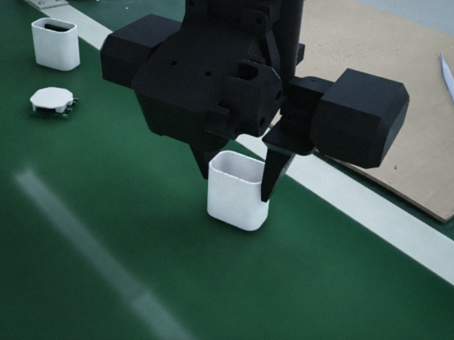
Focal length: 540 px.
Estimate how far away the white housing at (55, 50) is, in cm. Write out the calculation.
Real size ≈ 5.3 cm
Opposite edges: (53, 18), (57, 69)
Apparent size = √((57 - 53)² + (69 - 18)²) = 51 px
Distance = focal length × real size / apparent size = 540 × 5.3 / 51 = 56.1 cm
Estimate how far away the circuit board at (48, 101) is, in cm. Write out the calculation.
Real size ≈ 4.0 cm
Opposite edges: (30, 100), (76, 104)
Apparent size = √((76 - 30)² + (104 - 100)²) = 46 px
Distance = focal length × real size / apparent size = 540 × 4.0 / 46 = 47.0 cm
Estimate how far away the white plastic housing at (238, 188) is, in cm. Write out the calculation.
Real size ≈ 5.1 cm
Opposite edges: (237, 226), (240, 153)
Apparent size = √((240 - 237)² + (226 - 153)²) = 73 px
Distance = focal length × real size / apparent size = 540 × 5.1 / 73 = 37.7 cm
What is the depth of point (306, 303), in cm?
33.5
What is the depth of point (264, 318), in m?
0.322
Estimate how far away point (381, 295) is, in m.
0.346
